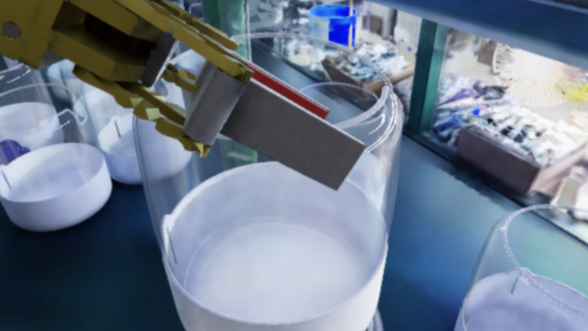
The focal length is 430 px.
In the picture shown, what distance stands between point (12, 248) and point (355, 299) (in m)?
0.65

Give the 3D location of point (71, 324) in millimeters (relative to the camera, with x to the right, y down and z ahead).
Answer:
(-300, 214, 584)

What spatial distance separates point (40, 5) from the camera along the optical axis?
13.2cm

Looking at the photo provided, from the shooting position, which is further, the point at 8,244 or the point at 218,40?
the point at 8,244

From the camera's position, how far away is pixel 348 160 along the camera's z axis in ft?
0.59

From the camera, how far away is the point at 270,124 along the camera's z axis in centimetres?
16.6

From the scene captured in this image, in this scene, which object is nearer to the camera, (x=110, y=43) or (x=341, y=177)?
(x=110, y=43)

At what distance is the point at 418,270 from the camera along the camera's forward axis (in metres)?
0.65

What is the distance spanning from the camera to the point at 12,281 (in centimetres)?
64.5

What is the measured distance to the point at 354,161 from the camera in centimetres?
18.2

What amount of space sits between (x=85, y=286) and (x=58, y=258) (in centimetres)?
8.4

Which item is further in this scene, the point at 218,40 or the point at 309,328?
the point at 309,328

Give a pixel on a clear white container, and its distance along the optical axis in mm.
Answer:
(58,161), 666 mm

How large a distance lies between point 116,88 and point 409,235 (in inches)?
24.87

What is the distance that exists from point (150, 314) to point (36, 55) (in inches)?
20.88

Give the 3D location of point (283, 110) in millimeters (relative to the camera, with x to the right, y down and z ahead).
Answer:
(-4, -21, 166)

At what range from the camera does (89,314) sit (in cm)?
59.7

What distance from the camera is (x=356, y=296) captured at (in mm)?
285
